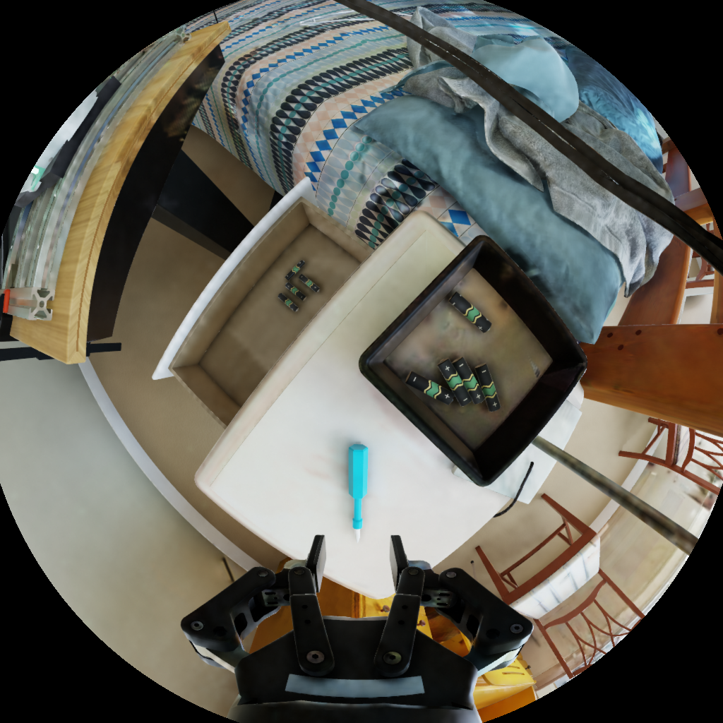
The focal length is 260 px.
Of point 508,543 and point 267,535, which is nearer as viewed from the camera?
point 267,535

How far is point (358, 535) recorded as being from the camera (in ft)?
0.924

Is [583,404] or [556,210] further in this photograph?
[583,404]

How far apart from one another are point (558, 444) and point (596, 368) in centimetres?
12.7

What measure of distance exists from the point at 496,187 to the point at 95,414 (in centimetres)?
168.3

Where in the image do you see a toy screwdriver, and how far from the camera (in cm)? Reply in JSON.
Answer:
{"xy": [355, 459], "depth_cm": 26.7}

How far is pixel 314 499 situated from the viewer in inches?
11.45

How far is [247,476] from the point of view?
28.8 centimetres

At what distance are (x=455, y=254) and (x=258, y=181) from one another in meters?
1.081

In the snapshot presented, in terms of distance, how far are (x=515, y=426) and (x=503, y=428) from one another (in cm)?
1.5

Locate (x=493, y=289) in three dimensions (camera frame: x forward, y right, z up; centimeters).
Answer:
(24.1, 13.7, 7.4)

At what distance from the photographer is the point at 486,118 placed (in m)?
0.170

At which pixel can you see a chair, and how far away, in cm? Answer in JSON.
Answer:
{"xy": [554, 577], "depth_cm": 58.9}

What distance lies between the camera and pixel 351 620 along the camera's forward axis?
69 mm

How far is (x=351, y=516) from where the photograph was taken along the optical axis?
0.293 metres

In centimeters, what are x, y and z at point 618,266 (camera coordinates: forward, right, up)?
(21.5, 34.5, 12.8)

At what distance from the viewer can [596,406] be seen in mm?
1006

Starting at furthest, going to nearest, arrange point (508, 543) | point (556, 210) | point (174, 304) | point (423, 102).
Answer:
point (508, 543) → point (174, 304) → point (423, 102) → point (556, 210)

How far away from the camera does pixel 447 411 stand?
24.7 centimetres

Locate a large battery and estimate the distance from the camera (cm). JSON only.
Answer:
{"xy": [465, 397], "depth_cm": 23.3}
